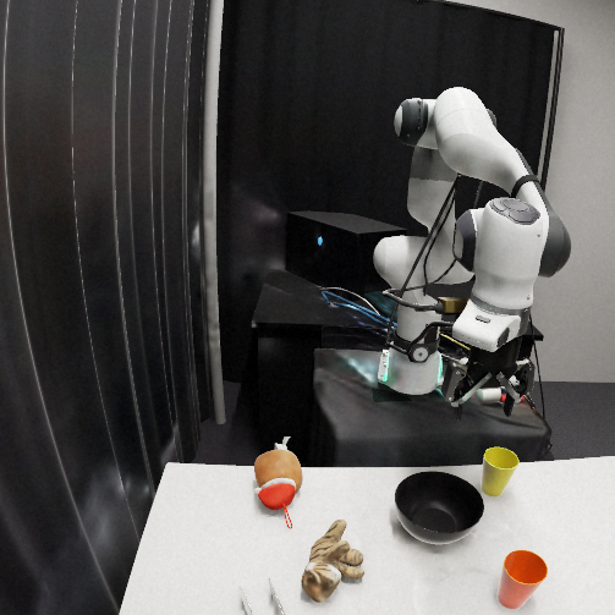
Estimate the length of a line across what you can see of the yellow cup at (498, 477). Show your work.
Physical size ≈ 10.6 cm
Edge pixels: (496, 496), (502, 447)
Size in the image = √((502 - 496)² + (496 - 447)²) = 49 px
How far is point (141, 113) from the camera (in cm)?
116.9
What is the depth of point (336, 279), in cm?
214.7
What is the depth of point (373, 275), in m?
2.12
